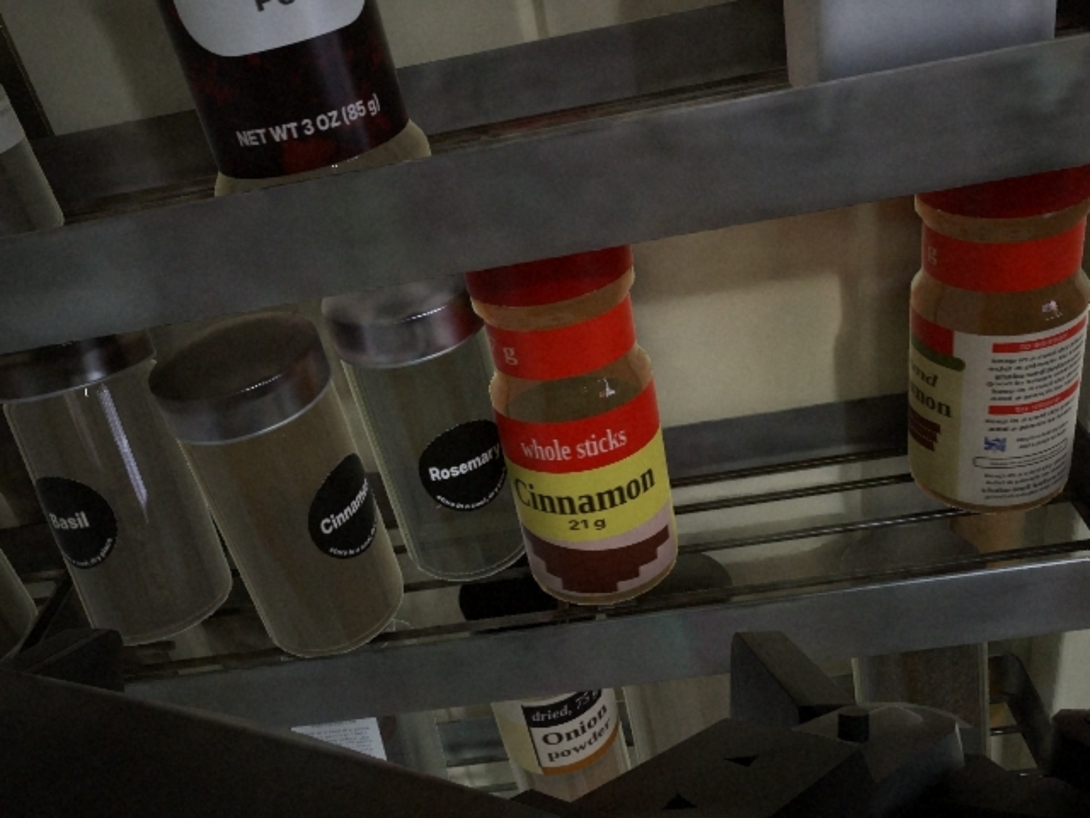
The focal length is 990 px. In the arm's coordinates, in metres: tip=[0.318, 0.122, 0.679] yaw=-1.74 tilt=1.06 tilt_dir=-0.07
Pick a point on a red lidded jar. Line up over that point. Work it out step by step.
Red lidded jar: at (985, 455)
Going straight down, the gripper lands: below the picture
Offset right in the picture ≈ 0.130 m
Offset up in the picture ≈ 0.121 m
Picture right, in the arm's axes = (cos(yaw), sin(yaw)) = (cos(-1.74), sin(-1.74)) = (-0.168, -0.986)
Picture up, in the arm's axes = (-sin(yaw), cos(yaw)) = (0.986, -0.168)
Move = offset right × picture right + offset up × picture up = 0.130 × (-0.168, -0.986) + 0.121 × (0.986, -0.168) = (0.097, -0.149) m
Target = tip + move = (0.318, 0.122) + (0.097, -0.149) = (0.415, -0.027) m
Distance to move = √(0.097² + (-0.149)²) = 0.178 m
Already lined up (within 0.02 m)? 0.178 ≥ 0.02, so no
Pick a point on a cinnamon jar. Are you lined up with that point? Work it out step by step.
Cinnamon jar: at (334, 580)
Going straight down, the gripper lands: below the picture
Offset right in the picture ≈ -0.053 m
Offset up in the picture ≈ 0.101 m
Picture right, in the arm's axes = (cos(yaw), sin(yaw)) = (cos(-1.74), sin(-1.74)) = (-0.168, -0.986)
Picture up, in the arm's axes = (-sin(yaw), cos(yaw)) = (0.986, -0.168)
Move = offset right × picture right + offset up × picture up = -0.053 × (-0.168, -0.986) + 0.101 × (0.986, -0.168) = (0.108, 0.035) m
Target = tip + move = (0.318, 0.122) + (0.108, 0.035) = (0.426, 0.157) m
Distance to move = √(0.108² + 0.035²) = 0.114 m
Lined up (within 0.02 m)? 0.114 ≥ 0.02, so no
